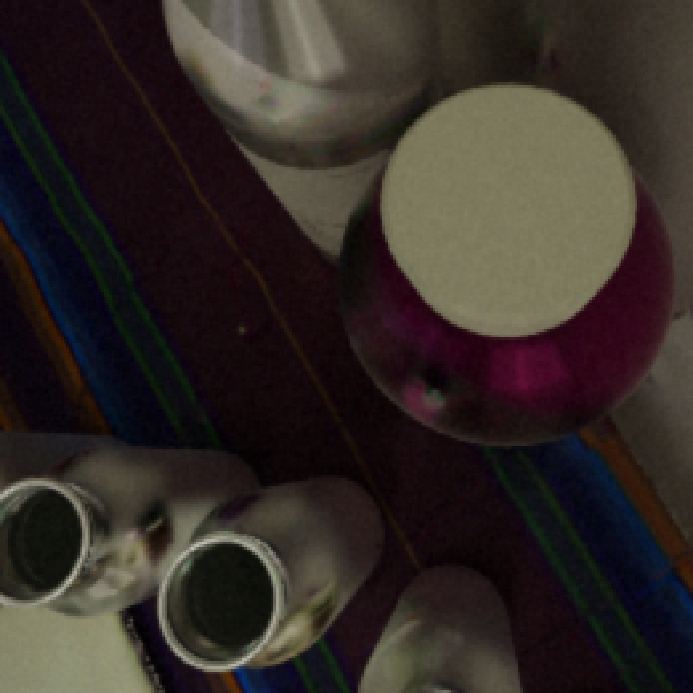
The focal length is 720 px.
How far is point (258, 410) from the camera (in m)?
0.364
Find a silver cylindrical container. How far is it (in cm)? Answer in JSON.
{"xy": [242, 601], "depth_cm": 27.5}
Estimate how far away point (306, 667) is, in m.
0.333
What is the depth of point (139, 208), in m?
0.395
